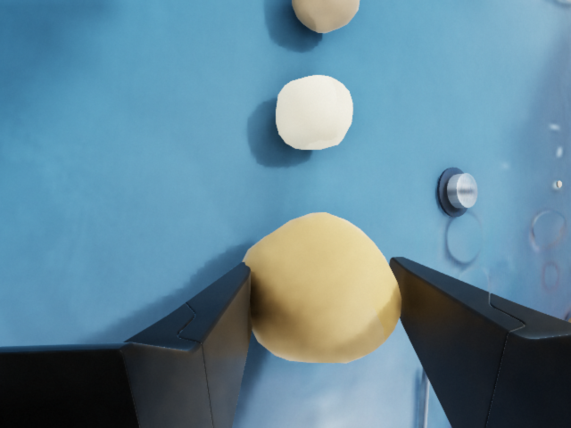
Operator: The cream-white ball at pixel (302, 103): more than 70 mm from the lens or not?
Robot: yes
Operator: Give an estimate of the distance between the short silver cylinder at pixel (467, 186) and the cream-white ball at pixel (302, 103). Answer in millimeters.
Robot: ~123 mm
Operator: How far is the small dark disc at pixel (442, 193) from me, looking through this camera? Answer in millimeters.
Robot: ~190 mm
